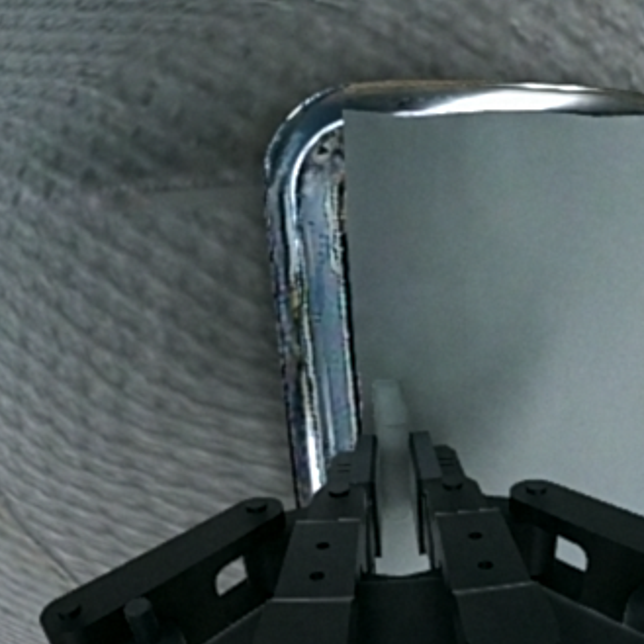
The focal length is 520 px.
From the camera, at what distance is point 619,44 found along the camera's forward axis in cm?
15.1

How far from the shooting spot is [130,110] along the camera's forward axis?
0.572 ft

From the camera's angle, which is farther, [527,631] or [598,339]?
[598,339]

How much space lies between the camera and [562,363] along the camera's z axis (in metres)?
0.161

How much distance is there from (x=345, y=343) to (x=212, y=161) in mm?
79

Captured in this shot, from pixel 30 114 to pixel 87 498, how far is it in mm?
159

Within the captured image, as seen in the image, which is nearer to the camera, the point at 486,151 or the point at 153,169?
the point at 486,151

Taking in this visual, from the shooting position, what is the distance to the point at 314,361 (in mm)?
164

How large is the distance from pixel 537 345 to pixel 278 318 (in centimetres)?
8.5

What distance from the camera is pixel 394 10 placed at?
0.160 meters

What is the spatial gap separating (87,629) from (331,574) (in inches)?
1.68

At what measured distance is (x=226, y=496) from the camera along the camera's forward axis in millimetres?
189

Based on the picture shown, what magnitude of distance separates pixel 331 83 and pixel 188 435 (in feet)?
0.445

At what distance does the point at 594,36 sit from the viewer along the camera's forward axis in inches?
5.98

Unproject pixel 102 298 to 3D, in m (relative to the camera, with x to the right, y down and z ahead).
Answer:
(-0.083, -0.010, 0.184)

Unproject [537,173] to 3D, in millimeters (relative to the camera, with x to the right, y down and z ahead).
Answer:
(66, -48, 149)

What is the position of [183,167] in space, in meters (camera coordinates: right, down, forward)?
(-0.050, -0.055, 0.175)

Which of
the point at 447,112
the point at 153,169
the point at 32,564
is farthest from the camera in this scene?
the point at 32,564

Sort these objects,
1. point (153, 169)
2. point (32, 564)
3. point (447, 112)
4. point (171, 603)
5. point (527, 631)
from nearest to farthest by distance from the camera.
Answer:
1. point (527, 631)
2. point (171, 603)
3. point (447, 112)
4. point (153, 169)
5. point (32, 564)

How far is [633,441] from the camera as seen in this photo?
0.539 ft

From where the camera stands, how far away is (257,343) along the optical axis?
180 millimetres

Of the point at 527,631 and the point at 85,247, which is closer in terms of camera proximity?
the point at 527,631
